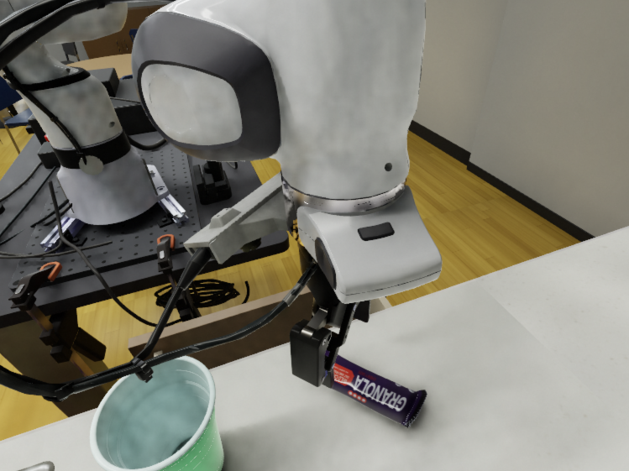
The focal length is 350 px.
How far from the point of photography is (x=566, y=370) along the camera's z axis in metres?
0.399

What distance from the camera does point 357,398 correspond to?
375 mm

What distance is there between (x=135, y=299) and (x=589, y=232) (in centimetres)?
233.2

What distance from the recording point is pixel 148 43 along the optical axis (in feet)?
0.616

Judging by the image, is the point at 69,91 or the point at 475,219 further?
the point at 475,219

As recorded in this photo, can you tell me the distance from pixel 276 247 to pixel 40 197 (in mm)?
588

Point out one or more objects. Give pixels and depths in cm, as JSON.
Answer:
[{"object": "snack bar", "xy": [388, 405], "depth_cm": 36.2}]

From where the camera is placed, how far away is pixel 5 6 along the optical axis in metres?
0.437

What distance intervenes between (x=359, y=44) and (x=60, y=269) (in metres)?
0.622

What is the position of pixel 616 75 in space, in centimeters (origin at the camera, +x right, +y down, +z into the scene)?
(132.7, -70.0, 151.3)

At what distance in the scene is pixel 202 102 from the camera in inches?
7.41

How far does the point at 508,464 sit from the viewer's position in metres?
0.328

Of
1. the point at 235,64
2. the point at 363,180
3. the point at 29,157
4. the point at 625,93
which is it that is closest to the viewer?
the point at 235,64

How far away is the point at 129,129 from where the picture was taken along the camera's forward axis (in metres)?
1.059

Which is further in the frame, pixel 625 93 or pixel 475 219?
pixel 475 219

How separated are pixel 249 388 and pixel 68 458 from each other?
7.44 inches

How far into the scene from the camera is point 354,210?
8.38 inches

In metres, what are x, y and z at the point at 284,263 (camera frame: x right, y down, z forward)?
(-0.160, 0.147, 1.837)
